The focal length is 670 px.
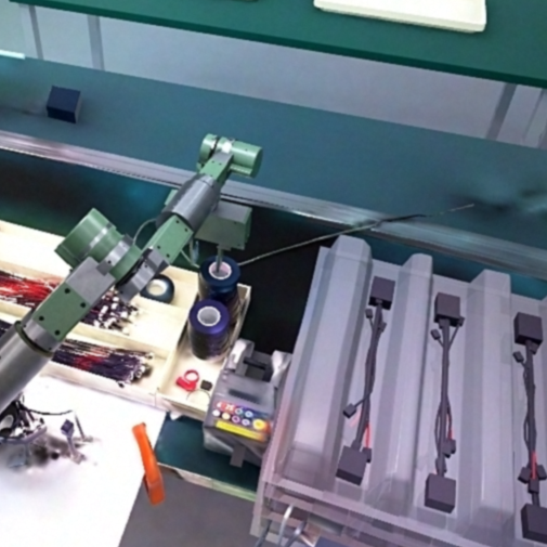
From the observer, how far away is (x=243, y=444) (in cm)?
119.4

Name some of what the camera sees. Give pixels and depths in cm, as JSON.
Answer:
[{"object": "black cable harness", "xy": [441, 493], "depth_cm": 100.4}]

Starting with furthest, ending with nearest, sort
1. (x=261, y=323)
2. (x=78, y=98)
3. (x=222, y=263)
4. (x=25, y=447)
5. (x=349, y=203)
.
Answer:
(x=78, y=98)
(x=349, y=203)
(x=261, y=323)
(x=222, y=263)
(x=25, y=447)

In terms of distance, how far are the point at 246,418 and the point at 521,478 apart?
417 mm

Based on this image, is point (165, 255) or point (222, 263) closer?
point (165, 255)

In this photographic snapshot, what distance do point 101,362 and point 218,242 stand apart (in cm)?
33.1

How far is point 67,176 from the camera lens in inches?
66.14

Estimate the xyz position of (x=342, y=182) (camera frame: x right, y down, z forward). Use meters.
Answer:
(0.205, -0.277, 2.016)

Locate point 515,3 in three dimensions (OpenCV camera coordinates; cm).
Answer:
(90.9, -101.9, 248.3)

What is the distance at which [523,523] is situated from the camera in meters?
1.007

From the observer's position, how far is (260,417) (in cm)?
116.8

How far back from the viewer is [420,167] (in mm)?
2091

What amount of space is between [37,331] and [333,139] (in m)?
1.498

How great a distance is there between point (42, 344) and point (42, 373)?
51.4 centimetres

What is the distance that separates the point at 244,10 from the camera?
231.5 centimetres

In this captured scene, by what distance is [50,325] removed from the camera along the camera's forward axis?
82.6cm

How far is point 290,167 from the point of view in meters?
2.042

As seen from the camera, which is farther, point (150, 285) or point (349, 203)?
point (349, 203)
